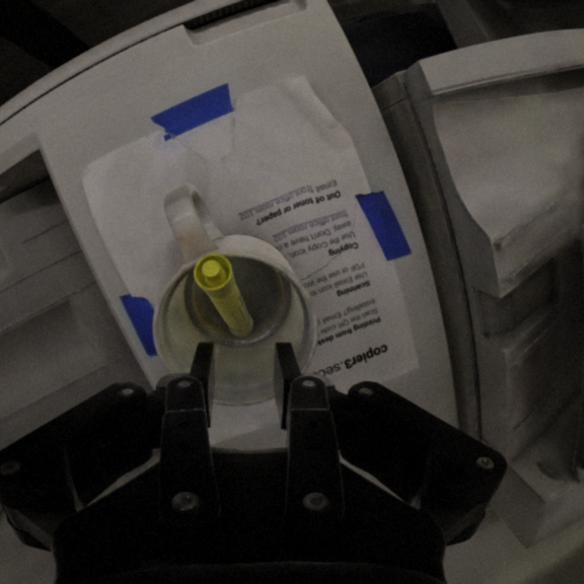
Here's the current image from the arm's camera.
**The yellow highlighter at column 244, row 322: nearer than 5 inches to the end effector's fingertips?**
yep

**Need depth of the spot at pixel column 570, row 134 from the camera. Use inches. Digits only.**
9.2

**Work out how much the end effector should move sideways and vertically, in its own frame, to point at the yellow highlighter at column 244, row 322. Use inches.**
0.1 to the right / 0.5 down

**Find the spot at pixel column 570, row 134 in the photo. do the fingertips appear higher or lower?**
lower

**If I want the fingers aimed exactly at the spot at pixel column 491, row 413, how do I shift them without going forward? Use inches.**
9.7 to the right / 4.7 down

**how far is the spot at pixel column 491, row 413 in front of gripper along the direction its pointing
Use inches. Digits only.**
4.0

